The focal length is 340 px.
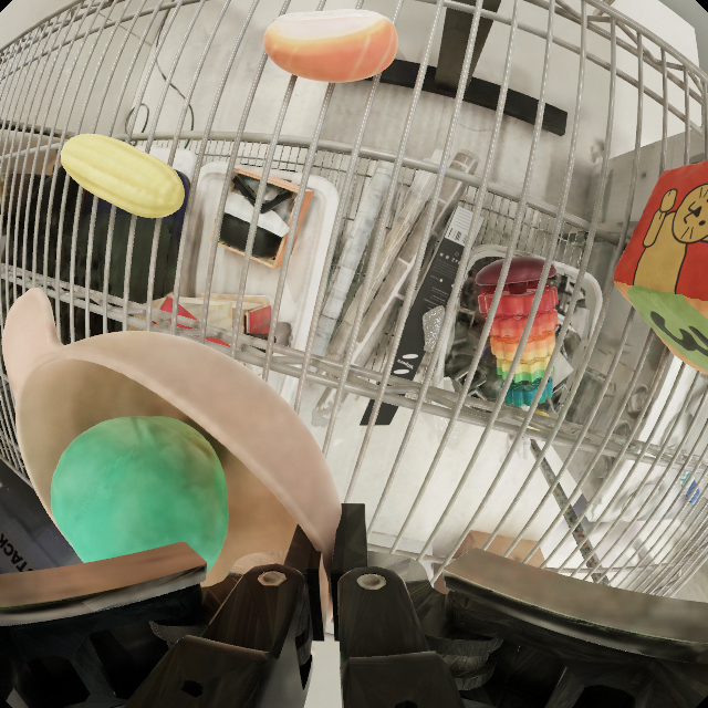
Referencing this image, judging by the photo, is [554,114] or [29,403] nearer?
[29,403]

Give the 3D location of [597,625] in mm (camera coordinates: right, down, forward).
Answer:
(31, 35, 25)

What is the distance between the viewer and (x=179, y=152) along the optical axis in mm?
525

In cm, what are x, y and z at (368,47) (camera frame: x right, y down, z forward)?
(0.6, -12.3, 9.7)

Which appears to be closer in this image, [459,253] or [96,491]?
[96,491]

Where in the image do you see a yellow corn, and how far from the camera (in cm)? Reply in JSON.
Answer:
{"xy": [137, 193], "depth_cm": 12.5}

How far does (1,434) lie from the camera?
10.27 inches

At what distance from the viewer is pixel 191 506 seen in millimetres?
84

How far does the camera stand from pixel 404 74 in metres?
0.655

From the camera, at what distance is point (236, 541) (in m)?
0.130

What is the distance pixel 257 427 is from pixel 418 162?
132mm

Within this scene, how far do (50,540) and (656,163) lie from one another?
1305mm

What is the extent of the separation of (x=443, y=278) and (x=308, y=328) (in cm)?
25.9

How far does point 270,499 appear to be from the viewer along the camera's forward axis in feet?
0.423

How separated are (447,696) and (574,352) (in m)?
0.727

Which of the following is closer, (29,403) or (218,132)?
(29,403)

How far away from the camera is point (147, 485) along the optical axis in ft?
0.248

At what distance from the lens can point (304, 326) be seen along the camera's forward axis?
594mm
